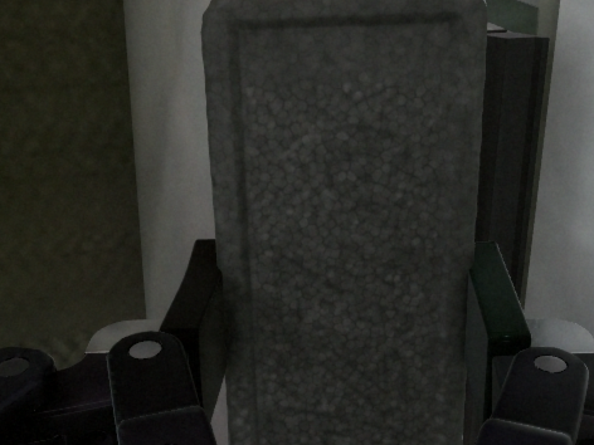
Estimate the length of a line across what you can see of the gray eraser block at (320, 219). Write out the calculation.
True size ≈ 4.8 cm
Edge pixels: (213, 219), (475, 219)
Size in the image = 475 − 213 = 262 px
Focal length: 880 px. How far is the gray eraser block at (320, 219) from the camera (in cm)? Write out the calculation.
Distance from the camera = focal length × true size / size in the image = 880 × 4.8 / 262 = 16.1 cm
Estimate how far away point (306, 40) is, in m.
0.149
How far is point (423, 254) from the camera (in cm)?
16.6
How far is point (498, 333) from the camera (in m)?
0.146
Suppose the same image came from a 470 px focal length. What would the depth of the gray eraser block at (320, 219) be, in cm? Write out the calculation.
Distance from the camera = focal length × true size / size in the image = 470 × 4.8 / 262 = 8.6 cm
